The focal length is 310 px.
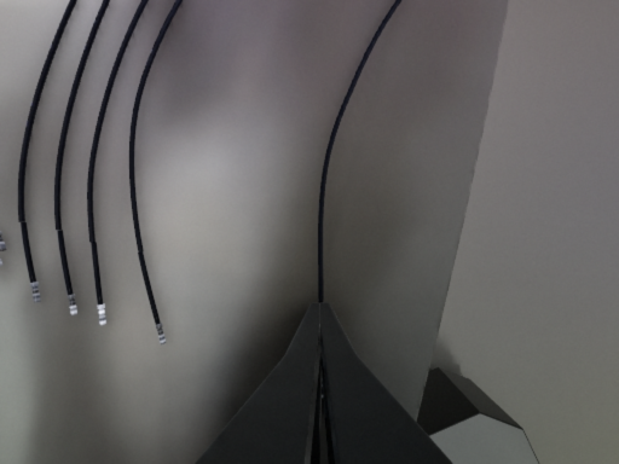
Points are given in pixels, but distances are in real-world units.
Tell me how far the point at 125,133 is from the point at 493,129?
959 mm

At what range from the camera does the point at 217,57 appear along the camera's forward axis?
0.115m

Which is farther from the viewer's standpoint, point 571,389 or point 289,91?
point 571,389

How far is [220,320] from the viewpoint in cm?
11.3

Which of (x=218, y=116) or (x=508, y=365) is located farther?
(x=508, y=365)

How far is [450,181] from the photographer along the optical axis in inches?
4.39

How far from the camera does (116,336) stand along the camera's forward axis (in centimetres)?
11.4

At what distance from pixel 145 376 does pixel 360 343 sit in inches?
3.18

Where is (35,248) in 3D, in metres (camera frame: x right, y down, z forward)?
(-0.104, 0.006, 0.116)

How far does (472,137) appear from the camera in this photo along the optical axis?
0.366 feet

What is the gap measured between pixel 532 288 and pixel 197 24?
3.249 ft

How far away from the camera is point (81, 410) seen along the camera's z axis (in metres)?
0.114

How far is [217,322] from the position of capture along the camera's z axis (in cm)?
11.3

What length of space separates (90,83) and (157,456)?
142 millimetres

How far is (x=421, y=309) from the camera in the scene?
111 mm

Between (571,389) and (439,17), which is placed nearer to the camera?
(439,17)

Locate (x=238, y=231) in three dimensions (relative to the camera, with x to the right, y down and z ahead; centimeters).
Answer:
(-2.6, 0.0, 11.4)

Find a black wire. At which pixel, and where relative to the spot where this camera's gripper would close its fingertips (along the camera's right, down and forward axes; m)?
[97, 274], offset (-0.082, -0.014, 0.004)
